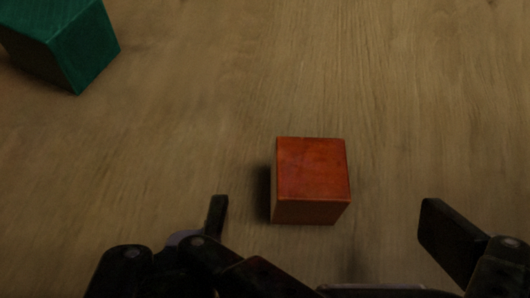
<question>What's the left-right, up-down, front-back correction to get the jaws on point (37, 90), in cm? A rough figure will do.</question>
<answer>left 18 cm; up 4 cm; forward 10 cm</answer>
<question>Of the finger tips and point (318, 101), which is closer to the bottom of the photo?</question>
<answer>the finger tips</answer>
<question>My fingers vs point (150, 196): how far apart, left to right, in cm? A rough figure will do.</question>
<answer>left 9 cm</answer>
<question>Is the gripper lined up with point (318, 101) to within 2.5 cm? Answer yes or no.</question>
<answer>no</answer>
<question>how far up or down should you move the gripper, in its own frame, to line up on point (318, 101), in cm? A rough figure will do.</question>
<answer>up 3 cm</answer>
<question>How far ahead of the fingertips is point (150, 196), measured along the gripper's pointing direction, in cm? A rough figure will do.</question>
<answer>5 cm</answer>
